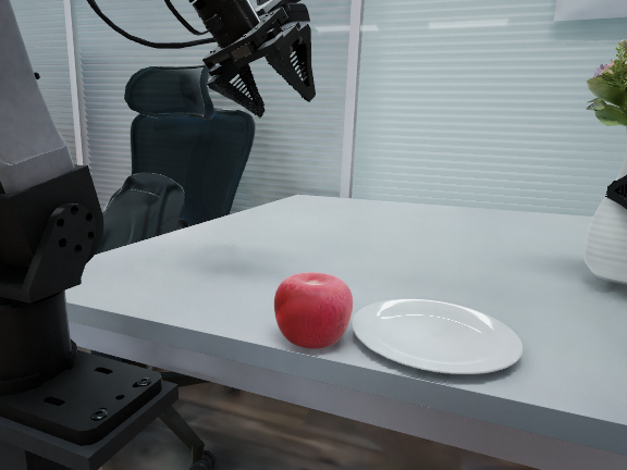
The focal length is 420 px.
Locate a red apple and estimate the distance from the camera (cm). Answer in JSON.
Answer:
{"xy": [328, 308], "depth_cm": 36.5}

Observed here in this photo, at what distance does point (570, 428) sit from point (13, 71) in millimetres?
444

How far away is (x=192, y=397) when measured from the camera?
1510mm

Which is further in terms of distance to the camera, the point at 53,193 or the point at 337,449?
the point at 337,449

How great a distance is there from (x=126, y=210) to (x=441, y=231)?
3.143 ft

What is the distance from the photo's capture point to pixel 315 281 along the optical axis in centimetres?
40.0

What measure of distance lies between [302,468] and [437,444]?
1.441 feet

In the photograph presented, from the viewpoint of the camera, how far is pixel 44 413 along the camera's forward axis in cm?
25.4

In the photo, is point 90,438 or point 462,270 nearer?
point 90,438

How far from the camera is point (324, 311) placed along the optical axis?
36.4cm

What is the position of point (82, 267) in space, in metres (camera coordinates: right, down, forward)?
(-0.164, 0.023, 0.294)

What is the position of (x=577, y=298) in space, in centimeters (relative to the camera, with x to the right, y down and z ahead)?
(33.0, 8.0, 53.9)

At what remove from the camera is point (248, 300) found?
1.623 feet

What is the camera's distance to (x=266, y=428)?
53.95 inches

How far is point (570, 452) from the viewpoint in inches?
13.47

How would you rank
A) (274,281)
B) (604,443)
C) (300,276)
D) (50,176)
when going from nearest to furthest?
(50,176)
(604,443)
(300,276)
(274,281)

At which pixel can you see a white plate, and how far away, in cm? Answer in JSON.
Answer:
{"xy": [456, 346], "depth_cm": 39.4}

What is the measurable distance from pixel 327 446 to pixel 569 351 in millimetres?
1071

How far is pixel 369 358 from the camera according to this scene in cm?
37.4
